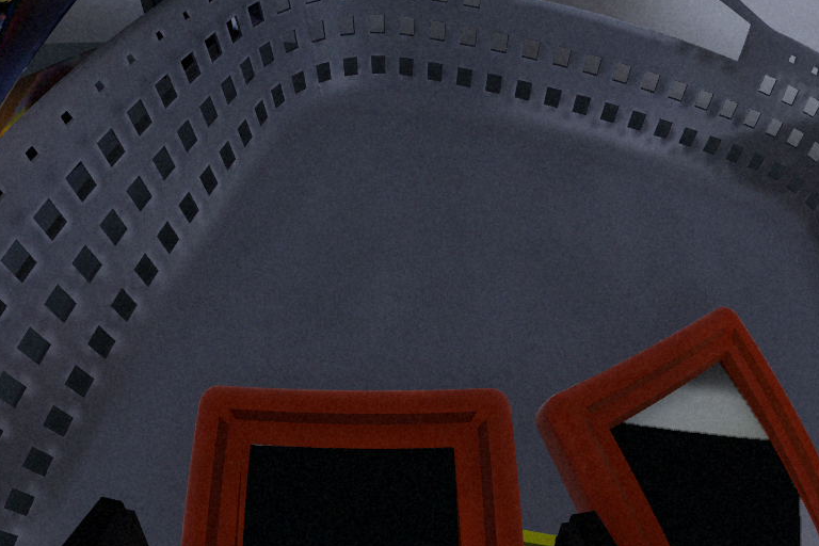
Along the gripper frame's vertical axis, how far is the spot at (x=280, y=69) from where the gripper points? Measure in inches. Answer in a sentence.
The TCP, moving up or down in the gripper's frame to center on the spot at (x=280, y=69), needs to go 3.8 inches up.
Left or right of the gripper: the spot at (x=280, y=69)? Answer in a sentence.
Relative to my fingers, the spot at (x=280, y=69) is on my left.
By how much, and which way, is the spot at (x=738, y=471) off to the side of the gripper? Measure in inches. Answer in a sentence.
The arm's lateral step to align the jaws with the spot at (x=738, y=471) is 4.0 inches right.
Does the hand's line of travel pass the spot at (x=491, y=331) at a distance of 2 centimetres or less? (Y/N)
N
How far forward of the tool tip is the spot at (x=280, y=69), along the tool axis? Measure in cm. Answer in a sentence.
The approach depth from the fingertips to the spot at (x=280, y=69) is about 10.8 centimetres.
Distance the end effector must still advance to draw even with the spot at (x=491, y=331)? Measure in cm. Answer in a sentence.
Counting only the direction the gripper points, the spot at (x=491, y=331) is ahead of the jaw tips by 5.4 centimetres.
